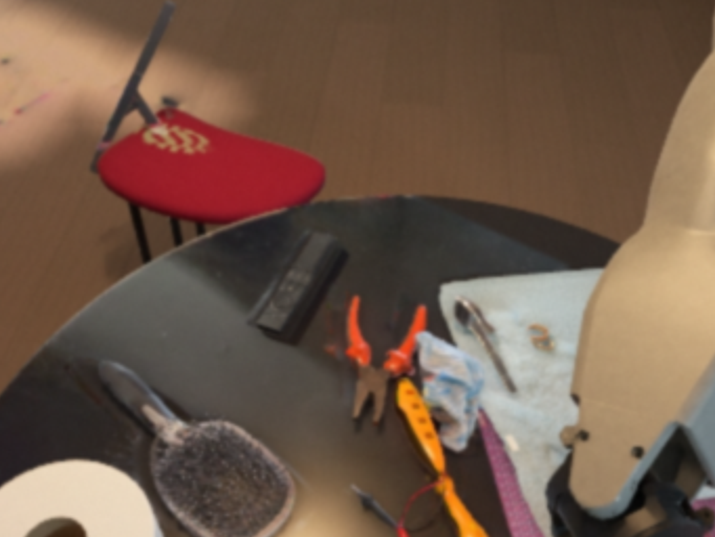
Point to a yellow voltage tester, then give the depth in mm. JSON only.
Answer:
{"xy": [414, 433], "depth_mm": 825}

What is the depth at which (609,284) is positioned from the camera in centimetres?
49.0

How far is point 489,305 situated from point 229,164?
34.10 inches

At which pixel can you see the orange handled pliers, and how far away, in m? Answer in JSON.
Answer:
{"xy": [359, 359], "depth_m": 0.890}

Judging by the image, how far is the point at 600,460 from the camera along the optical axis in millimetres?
434

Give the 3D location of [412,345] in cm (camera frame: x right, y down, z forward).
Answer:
(5.9, 8.3, 90.6)

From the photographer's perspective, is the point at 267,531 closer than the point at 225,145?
Yes

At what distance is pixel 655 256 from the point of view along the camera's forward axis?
1.595 ft

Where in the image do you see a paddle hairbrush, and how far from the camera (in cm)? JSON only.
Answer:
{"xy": [237, 477], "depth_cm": 78.7}

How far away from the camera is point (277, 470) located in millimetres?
802

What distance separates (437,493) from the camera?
0.80 m

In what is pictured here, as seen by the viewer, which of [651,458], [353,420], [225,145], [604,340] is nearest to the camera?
[651,458]

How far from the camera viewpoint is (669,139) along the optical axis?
54.2cm

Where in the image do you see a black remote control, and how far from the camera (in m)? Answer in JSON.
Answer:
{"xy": [309, 263], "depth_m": 1.000}

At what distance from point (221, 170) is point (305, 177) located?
170 mm

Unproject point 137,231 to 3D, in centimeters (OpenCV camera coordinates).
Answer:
(-47.2, -7.9, 177.5)

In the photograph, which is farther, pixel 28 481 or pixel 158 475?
pixel 158 475

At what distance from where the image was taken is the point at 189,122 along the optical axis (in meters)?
1.77

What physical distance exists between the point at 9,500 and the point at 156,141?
1260 mm

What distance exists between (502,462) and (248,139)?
1.08 metres

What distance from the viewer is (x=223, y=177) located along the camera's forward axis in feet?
5.39
